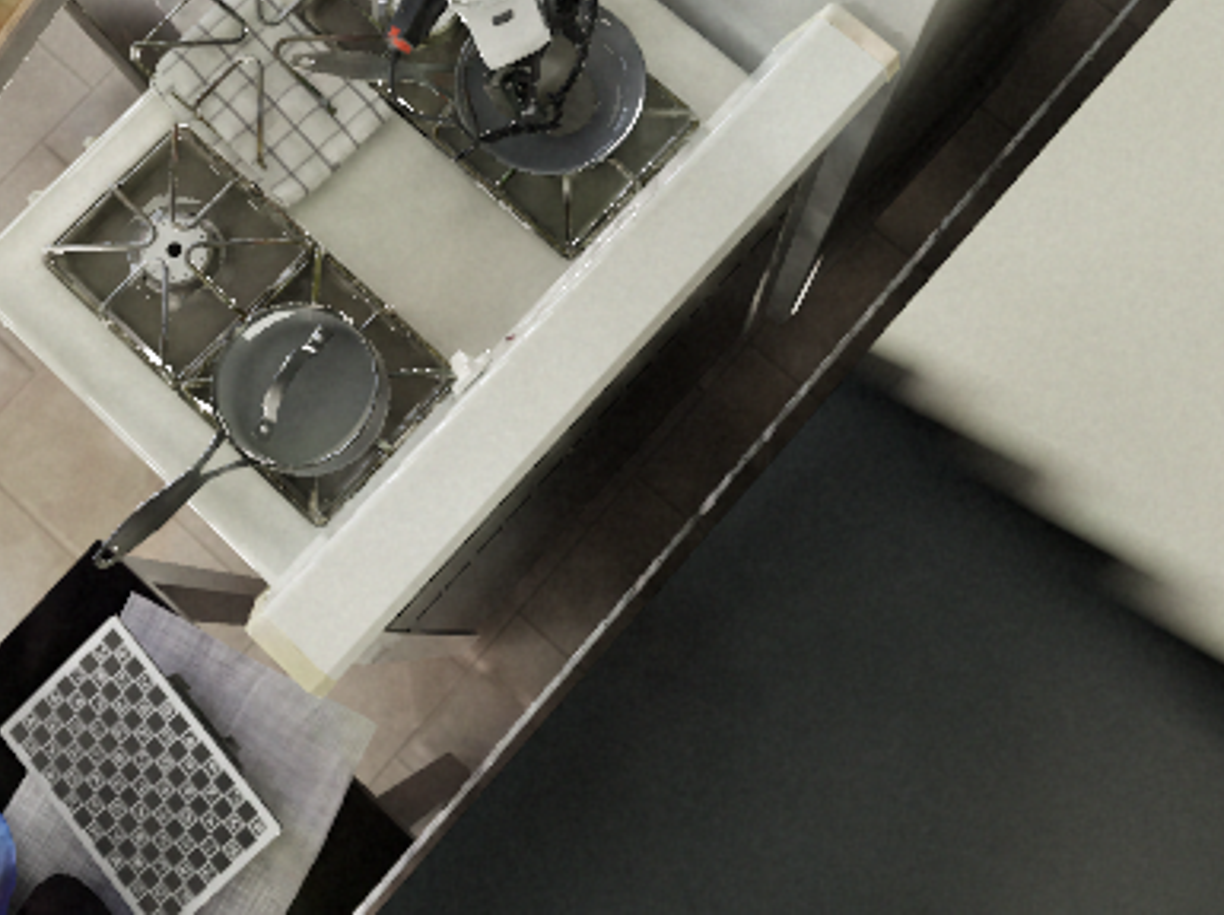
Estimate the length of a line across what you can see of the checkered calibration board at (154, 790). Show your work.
Actual size ≈ 29.9 cm
Edges: (56, 673), (229, 879)
Apparent size = sqrt((229 - 56)^2 + (879 - 673)^2) = 269 px
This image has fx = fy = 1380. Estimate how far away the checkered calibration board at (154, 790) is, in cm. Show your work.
Depth = focal length * actual size / apparent size = 1380 * 29.9 / 269 = 153.4 cm
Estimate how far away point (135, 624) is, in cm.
158.5
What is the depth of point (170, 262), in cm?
150.9
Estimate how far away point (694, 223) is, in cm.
122.1
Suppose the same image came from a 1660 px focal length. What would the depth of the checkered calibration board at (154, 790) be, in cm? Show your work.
Depth = focal length * actual size / apparent size = 1660 * 29.9 / 269 = 184.5 cm
